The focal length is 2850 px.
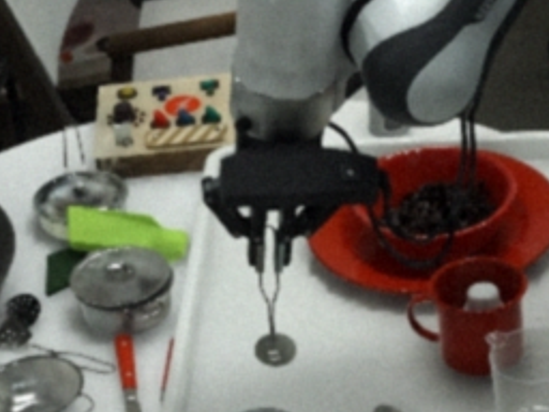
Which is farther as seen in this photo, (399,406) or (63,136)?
(63,136)

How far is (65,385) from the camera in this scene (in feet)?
8.846

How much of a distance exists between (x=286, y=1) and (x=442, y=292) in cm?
48.6

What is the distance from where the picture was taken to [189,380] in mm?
2708

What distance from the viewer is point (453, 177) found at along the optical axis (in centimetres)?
290.0

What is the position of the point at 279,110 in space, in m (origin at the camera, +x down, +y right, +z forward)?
(-0.079, 0.004, 2.364)

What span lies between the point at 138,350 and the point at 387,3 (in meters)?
0.593

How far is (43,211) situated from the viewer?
2.936m

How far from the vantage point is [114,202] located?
9.640 feet

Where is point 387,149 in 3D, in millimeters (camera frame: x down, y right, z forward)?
(-59, 117, 2974)

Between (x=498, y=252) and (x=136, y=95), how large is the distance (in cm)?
49.3

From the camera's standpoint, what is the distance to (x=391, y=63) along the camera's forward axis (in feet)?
7.463

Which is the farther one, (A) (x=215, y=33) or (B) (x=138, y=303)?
(A) (x=215, y=33)

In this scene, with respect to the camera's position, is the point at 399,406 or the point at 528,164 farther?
the point at 528,164

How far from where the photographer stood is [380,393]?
2663mm

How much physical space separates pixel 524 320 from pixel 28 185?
1.961 ft

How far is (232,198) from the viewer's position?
2347 millimetres
